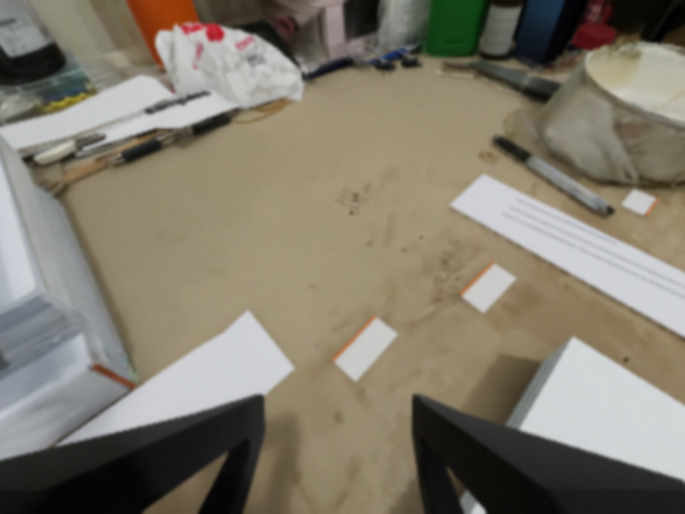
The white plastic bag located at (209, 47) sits 383 mm from the camera.
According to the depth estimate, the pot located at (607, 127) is 256 mm from the camera.
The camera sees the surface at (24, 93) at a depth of 375 mm.
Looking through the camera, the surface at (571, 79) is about 291 mm away.
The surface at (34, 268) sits 175 mm from the camera.
